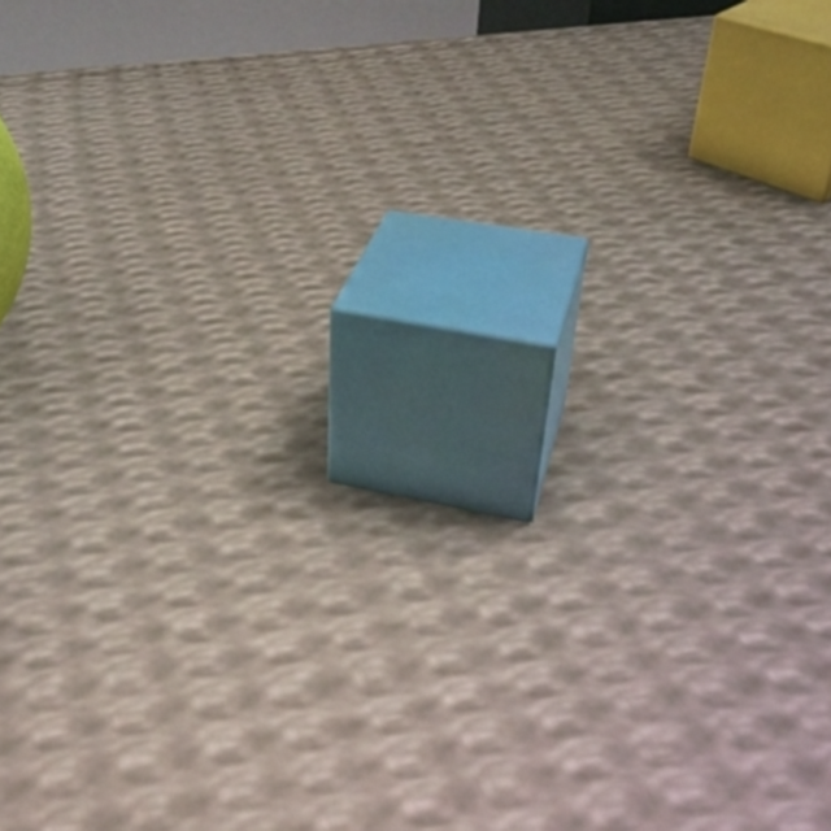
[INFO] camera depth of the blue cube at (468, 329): 19.5 cm
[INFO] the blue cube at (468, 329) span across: 4.1 cm
